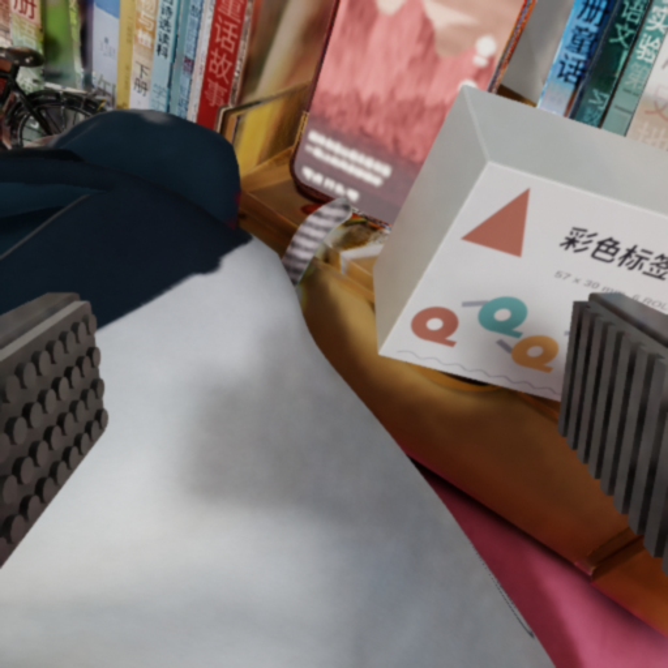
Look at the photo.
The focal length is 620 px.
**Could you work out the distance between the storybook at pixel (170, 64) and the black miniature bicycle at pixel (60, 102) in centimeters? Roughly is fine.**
7

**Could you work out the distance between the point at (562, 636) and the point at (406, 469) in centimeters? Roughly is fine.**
14

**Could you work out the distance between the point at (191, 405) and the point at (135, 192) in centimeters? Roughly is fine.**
6

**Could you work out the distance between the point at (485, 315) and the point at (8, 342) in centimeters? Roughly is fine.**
17

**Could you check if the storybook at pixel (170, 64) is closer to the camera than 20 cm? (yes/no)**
no

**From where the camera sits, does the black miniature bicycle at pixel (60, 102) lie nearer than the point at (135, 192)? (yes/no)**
no

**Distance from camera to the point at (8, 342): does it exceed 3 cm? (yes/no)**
yes

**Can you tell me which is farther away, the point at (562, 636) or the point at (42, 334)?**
point at (562, 636)

